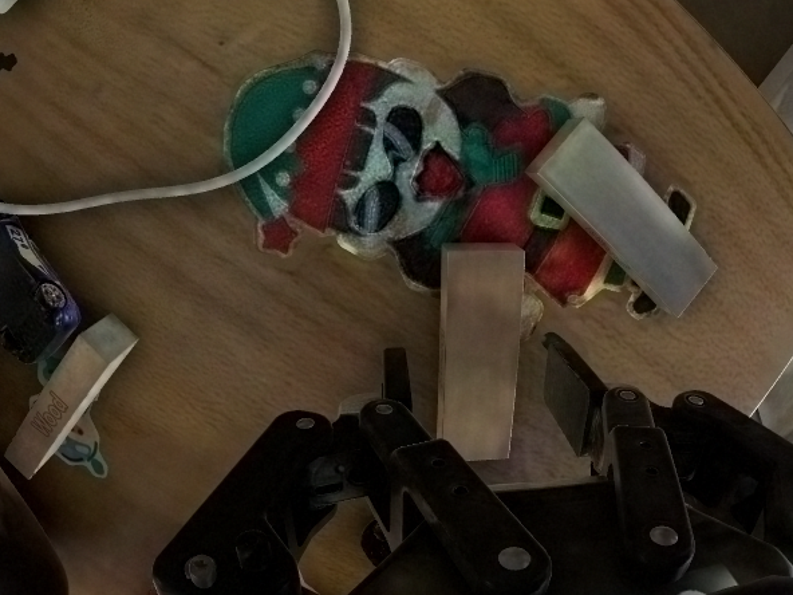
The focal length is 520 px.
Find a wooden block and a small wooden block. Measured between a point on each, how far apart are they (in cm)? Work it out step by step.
Wooden block: at (485, 389), depth ~ 17.0 cm
Small wooden block: at (46, 433), depth ~ 15.8 cm
Gap in the image plane ~ 16.1 cm
Depth gap = 17.0 - 15.8 = 1.2 cm
Straight-line distance = sqrt(gap in the image plane**2 + depth gap**2) = sqrt(16.1**2 + 1.2**2) = 16.1 cm
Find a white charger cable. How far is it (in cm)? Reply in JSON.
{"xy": [311, 114], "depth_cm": 15.2}
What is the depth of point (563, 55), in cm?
15.7
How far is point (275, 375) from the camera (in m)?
0.18
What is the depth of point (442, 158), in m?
0.17
